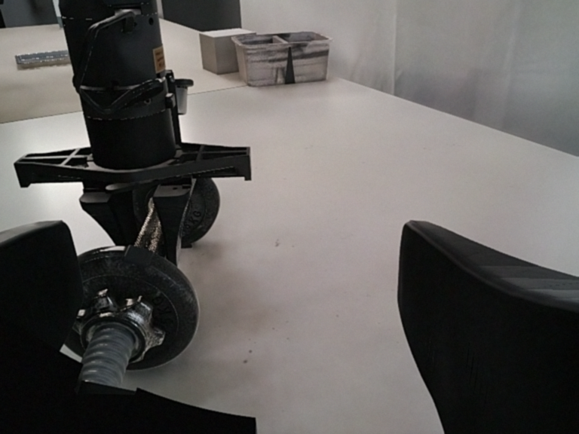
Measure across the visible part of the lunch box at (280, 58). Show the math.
Physical size ≈ 19.6 cm
Edge pixels: (238, 61), (328, 55)
Apparent size = √((328 − 238)² + (61 − 55)²) = 90 px
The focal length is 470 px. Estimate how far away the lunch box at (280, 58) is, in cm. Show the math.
Distance from the camera = focal length × physical size ÷ apparent size = 470 × 19.6 ÷ 90 = 102.4 cm
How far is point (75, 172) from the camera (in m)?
0.318
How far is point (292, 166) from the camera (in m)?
0.624
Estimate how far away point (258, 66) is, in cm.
97.7
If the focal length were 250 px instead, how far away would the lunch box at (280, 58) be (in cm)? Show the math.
Distance from the camera = focal length × physical size ÷ apparent size = 250 × 19.6 ÷ 90 = 54.4 cm
